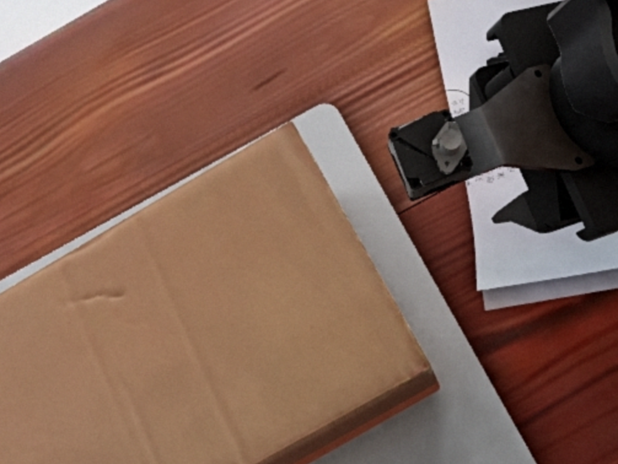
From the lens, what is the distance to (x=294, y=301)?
420 mm

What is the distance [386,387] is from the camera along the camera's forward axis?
15.78 inches

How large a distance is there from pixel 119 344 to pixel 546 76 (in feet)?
0.77

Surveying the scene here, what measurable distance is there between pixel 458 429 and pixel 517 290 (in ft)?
0.30

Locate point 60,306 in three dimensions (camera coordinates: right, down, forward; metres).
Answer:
(-0.125, 0.037, 0.446)

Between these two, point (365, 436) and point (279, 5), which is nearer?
point (365, 436)

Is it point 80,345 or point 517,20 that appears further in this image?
point 80,345

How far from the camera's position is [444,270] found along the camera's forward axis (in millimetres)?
545

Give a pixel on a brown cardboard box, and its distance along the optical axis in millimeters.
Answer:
[254, 246], 431 millimeters

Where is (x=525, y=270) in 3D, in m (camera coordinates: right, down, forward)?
(0.126, 0.023, 0.524)

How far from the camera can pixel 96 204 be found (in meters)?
0.61

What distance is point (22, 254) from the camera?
61.1 cm

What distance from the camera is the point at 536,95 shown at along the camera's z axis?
0.36 meters

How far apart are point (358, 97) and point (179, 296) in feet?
0.71

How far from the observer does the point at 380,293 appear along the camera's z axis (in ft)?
1.35

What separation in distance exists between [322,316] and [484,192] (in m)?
0.18

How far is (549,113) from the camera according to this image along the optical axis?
0.36 m

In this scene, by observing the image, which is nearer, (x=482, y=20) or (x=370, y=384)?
(x=370, y=384)
